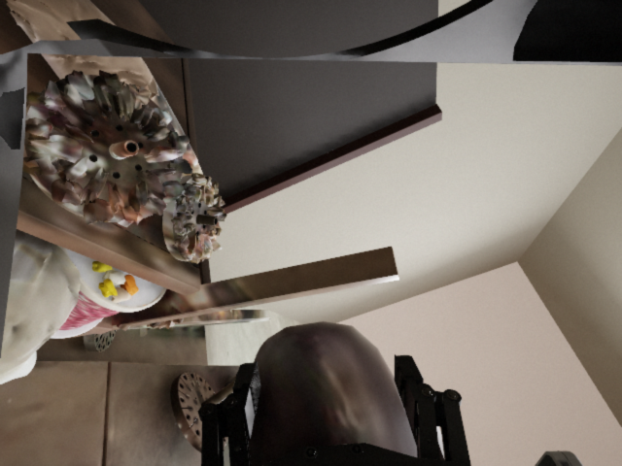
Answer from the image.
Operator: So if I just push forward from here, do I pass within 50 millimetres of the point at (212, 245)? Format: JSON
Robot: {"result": false}
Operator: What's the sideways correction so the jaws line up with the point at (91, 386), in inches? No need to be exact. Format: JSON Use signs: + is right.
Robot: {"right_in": -11}
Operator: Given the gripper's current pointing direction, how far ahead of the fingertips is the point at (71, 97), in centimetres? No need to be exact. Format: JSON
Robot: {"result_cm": 12}
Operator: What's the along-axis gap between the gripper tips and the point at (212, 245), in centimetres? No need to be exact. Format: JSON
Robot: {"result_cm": 22}
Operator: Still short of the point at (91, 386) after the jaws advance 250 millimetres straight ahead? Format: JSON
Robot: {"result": false}
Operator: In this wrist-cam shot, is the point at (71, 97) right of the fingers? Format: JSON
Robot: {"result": false}
